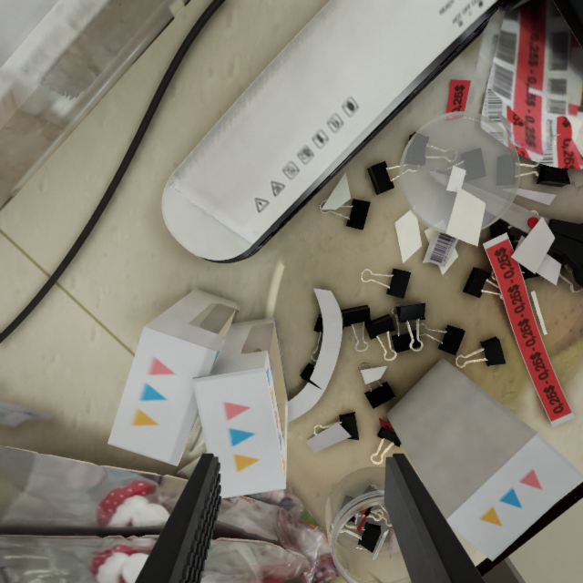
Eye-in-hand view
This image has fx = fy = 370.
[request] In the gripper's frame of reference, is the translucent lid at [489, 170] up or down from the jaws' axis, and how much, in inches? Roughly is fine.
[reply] 6 up
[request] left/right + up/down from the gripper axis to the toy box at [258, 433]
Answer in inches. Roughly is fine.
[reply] 1 to the left, 1 down
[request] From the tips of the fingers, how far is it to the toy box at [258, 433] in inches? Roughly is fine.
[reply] 3
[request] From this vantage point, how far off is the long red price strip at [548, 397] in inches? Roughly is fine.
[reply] 14
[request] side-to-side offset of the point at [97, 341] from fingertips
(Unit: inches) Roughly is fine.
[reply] 8 to the left
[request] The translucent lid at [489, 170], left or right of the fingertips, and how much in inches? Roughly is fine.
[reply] 7 to the right
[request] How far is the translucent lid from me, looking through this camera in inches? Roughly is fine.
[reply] 13
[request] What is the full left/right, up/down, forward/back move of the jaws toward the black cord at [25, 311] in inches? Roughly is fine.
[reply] 10 to the left, 1 up, 8 forward
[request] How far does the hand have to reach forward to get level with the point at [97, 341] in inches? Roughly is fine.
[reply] 8
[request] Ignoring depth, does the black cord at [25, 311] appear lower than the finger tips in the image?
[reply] no
